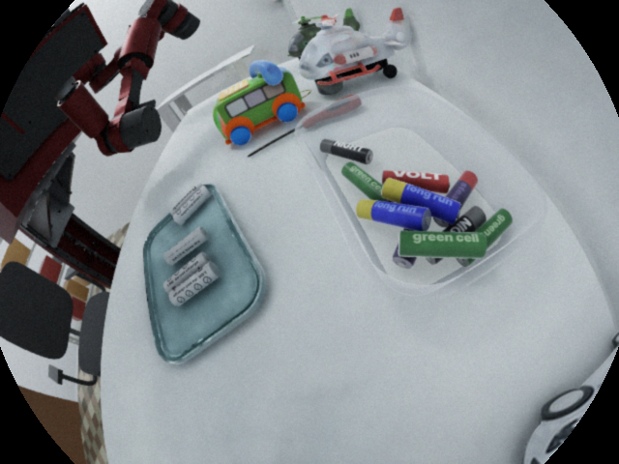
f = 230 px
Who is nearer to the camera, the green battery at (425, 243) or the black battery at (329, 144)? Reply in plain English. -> The green battery is nearer.
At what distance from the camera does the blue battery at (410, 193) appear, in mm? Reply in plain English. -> Around 123 mm.
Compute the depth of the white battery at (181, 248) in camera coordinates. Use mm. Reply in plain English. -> Roughly 184 mm from the viewpoint.
